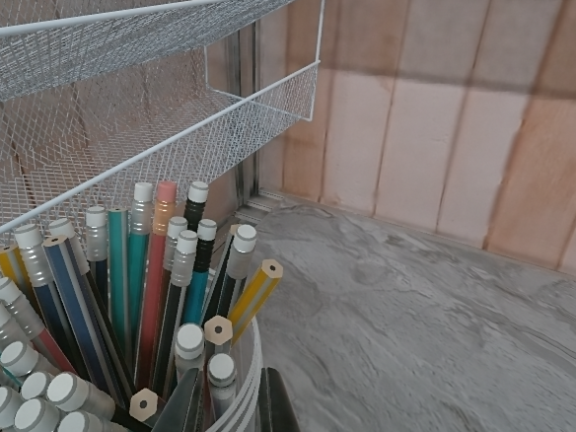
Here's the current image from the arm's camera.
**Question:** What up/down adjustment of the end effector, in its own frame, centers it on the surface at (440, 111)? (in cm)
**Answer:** Down: 2.8 centimetres

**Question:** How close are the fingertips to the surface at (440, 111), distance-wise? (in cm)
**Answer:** Around 38.4 centimetres

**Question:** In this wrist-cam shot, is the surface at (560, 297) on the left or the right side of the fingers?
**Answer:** Right

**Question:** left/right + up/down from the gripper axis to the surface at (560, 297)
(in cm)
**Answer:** Right: 26.5 centimetres, then down: 15.2 centimetres

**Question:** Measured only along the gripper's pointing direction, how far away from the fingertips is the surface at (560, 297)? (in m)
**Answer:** Around 0.205 metres

